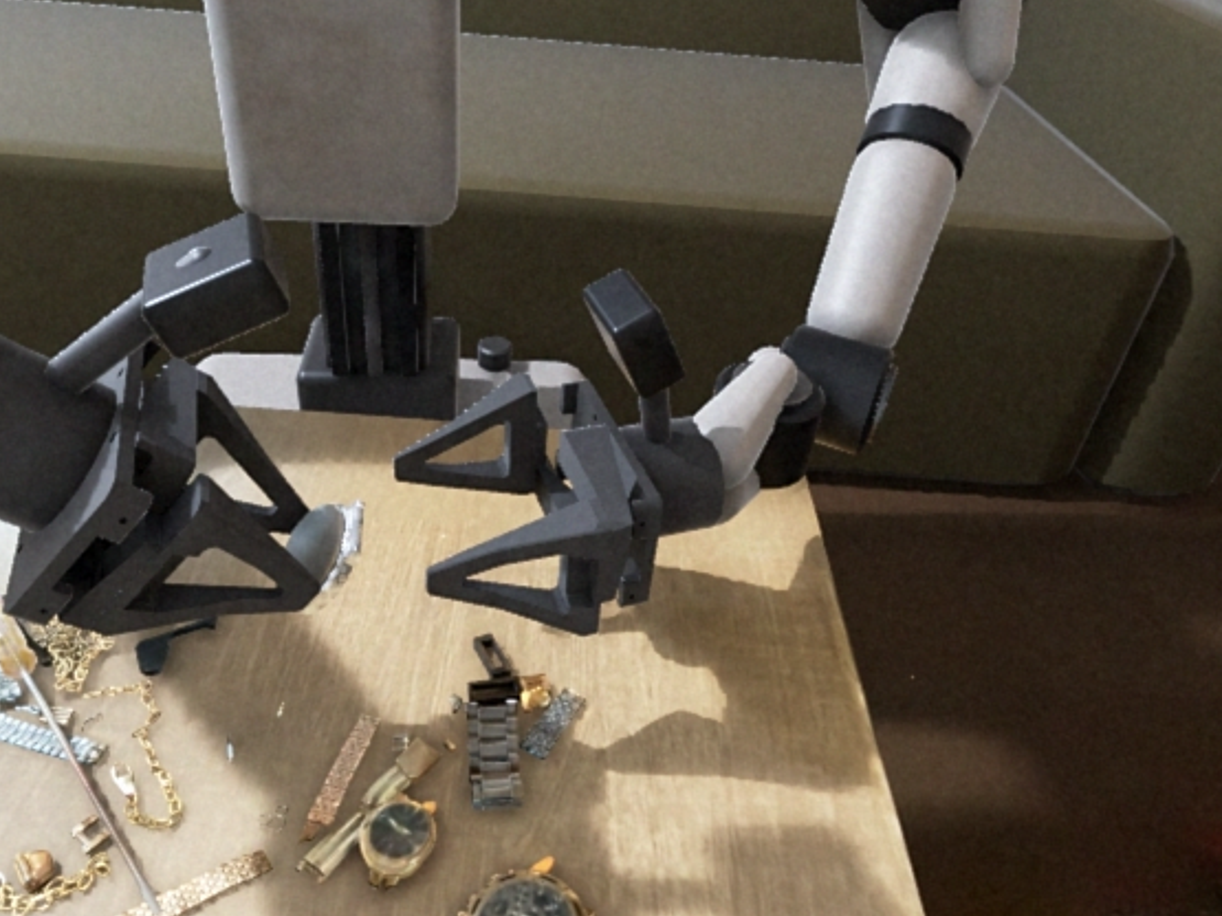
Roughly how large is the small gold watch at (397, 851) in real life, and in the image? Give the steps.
Real span ≈ 3.6 cm
Endpoints: (397, 794), (397, 882)
Span in pixels = 882 - 794 = 88 px
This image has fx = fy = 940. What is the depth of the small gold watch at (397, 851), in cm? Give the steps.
Distance = focal length * real span / span in pixels = 940 * 3.6 / 88 = 38.5 cm
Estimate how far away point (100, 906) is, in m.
0.36
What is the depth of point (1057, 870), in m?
0.86
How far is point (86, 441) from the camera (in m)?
0.31
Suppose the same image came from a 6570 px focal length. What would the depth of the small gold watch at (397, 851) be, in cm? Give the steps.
Distance = focal length * real span / span in pixels = 6570 * 3.6 / 88 = 268.8 cm
